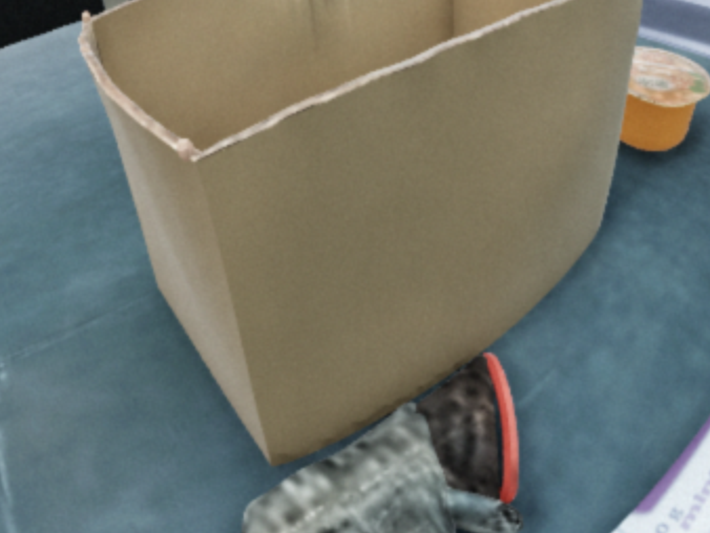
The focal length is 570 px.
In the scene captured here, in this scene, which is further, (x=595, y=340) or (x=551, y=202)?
(x=595, y=340)

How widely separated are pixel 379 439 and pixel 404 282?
0.211ft

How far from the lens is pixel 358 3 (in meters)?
0.28

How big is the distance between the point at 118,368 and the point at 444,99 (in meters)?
0.20

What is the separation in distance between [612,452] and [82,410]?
235 millimetres

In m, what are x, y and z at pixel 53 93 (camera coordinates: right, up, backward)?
(-0.328, 0.185, -0.534)

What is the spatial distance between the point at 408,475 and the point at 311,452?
0.05 m

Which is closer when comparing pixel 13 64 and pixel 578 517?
pixel 578 517

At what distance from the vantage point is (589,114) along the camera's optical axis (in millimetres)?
219

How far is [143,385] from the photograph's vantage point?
0.26 m

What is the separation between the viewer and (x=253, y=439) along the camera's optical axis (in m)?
0.23

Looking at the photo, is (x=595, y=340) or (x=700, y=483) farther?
(x=595, y=340)

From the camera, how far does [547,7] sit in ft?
0.56

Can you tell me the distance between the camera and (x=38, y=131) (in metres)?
0.47

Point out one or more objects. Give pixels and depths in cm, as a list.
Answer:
- orange jelly cup (650, 122): 35.1 cm
- brown cardboard box (293, 198): 14.1 cm

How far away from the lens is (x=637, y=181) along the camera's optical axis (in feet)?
1.15

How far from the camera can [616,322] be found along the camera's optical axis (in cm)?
27.0

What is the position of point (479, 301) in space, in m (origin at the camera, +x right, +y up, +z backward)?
(0.052, -0.015, -0.232)
